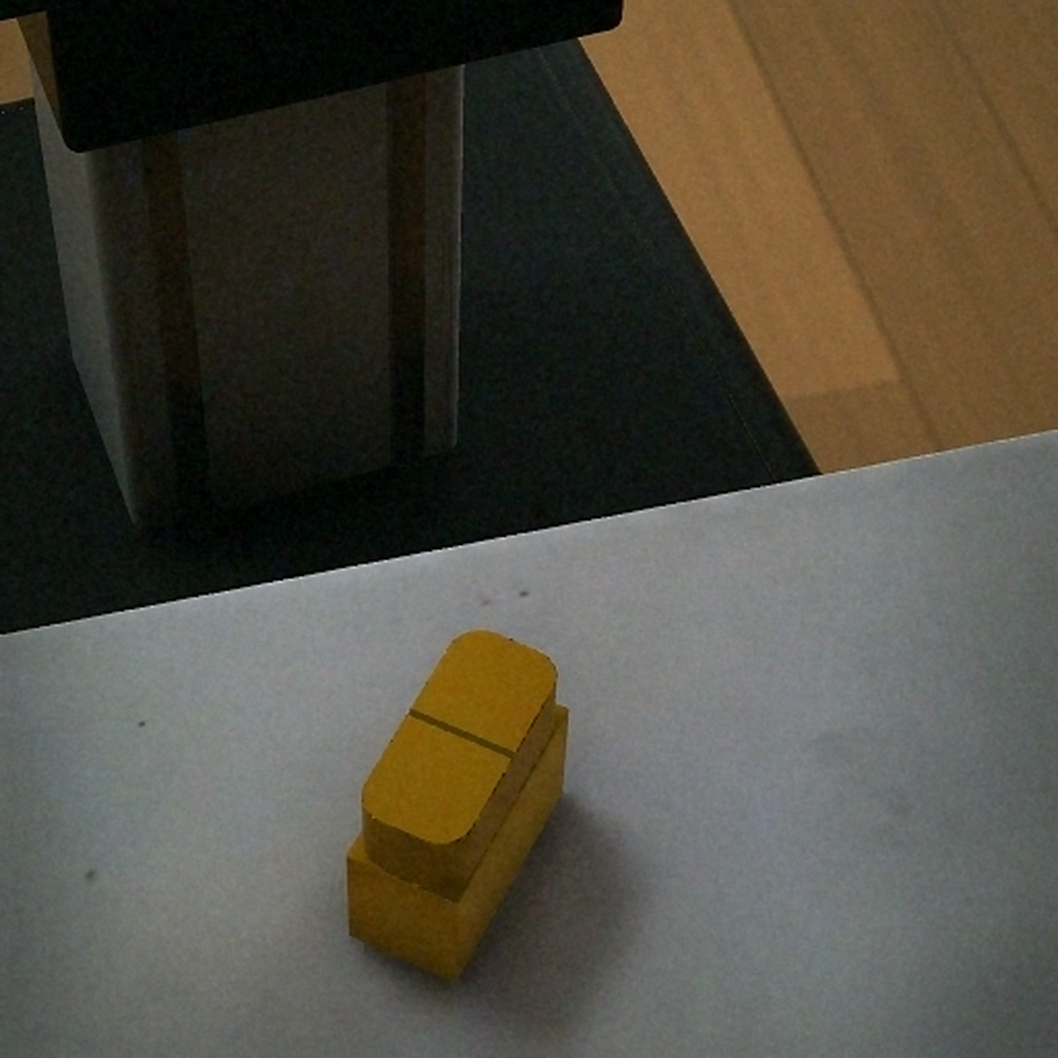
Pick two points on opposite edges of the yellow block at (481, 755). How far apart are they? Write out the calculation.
Physical size ≈ 8.3 cm
Edges: (375, 946), (540, 650)
Size in the image = √((540 − 375)² + (946 − 650)²) = 339 px
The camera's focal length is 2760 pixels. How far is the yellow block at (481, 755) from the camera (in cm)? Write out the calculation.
Depth = focal length × physical size / size in the image = 2760 × 8.3 / 339 = 67.6 cm
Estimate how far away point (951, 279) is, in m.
1.842
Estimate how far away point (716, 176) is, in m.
1.895
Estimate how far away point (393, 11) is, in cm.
101.0
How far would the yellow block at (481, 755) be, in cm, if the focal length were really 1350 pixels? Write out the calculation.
Depth = focal length × physical size / size in the image = 1350 × 8.3 / 339 = 33.1 cm
